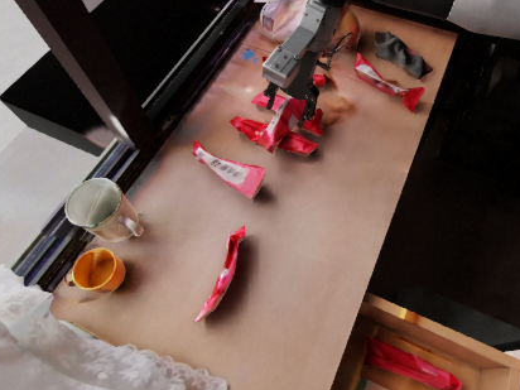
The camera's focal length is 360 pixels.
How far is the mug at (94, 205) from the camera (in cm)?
59.3
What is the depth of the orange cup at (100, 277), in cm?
59.0
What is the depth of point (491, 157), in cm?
162.3
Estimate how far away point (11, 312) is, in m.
0.46
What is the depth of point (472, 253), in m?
1.59
